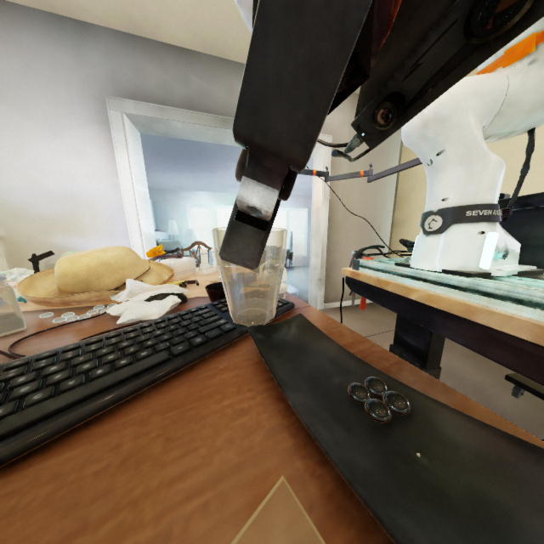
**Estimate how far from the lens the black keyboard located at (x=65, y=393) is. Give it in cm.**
Seen from the camera, the black keyboard located at (x=65, y=393) lies at a depth of 15 cm.

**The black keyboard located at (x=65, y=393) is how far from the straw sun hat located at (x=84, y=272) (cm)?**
The actual distance between the straw sun hat located at (x=84, y=272) and the black keyboard located at (x=65, y=393) is close to 38 cm.

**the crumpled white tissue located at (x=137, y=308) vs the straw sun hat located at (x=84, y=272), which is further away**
From the camera's viewpoint, the farther of the crumpled white tissue located at (x=137, y=308) and the straw sun hat located at (x=84, y=272) is the straw sun hat.

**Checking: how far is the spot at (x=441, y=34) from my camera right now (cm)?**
The estimated depth of the spot at (x=441, y=34) from the camera is 9 cm.

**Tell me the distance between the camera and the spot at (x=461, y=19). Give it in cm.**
In camera coordinates, the spot at (x=461, y=19) has a depth of 8 cm.

